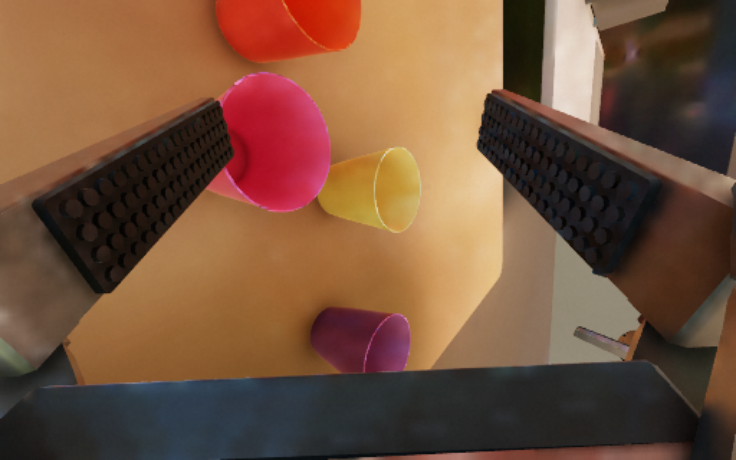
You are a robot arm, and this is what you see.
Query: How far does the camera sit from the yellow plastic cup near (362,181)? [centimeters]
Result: about 26 centimeters
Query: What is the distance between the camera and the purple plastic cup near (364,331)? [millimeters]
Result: about 272 millimeters
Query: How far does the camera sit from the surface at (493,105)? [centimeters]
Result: about 10 centimeters
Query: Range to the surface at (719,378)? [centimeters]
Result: about 2 centimeters
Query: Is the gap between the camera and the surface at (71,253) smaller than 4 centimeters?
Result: nope
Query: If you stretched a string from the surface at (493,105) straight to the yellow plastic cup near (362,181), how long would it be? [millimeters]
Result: about 164 millimeters
